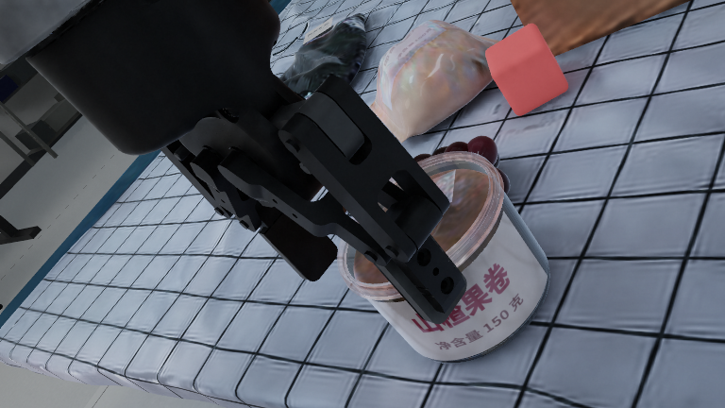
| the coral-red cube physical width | 3.7 centimetres |
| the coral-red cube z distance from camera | 43.0 centimetres |
